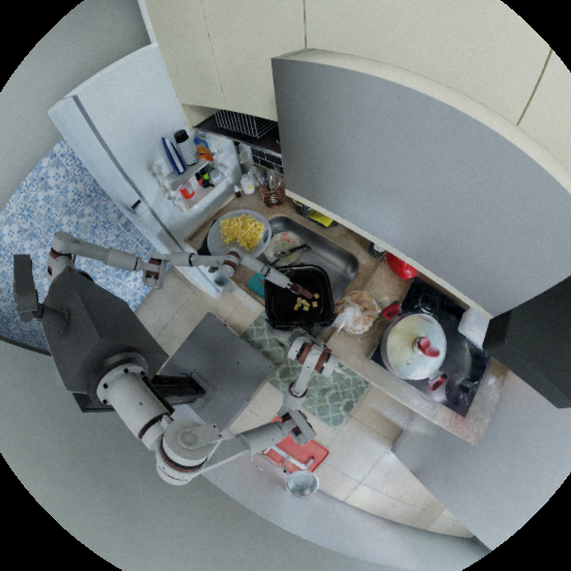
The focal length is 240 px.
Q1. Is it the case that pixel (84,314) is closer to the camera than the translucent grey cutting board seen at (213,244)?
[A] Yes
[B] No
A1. [A]

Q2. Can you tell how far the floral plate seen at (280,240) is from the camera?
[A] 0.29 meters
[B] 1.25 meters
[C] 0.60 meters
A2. [B]

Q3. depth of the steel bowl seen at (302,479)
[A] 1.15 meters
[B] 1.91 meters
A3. [A]

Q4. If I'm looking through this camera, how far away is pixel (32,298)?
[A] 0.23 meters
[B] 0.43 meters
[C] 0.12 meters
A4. [A]

